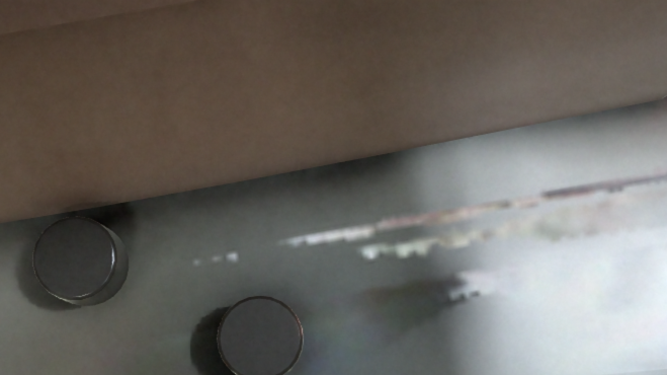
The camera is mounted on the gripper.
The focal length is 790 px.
1. For a two-finger grasp, how wide is the dark grey cap at (95, 263) (cm)?
Approximately 1.9 cm
2. What's the z-distance of the dark grey cap at (95, 263) from the camera (cm)?
Approximately 15.6 cm
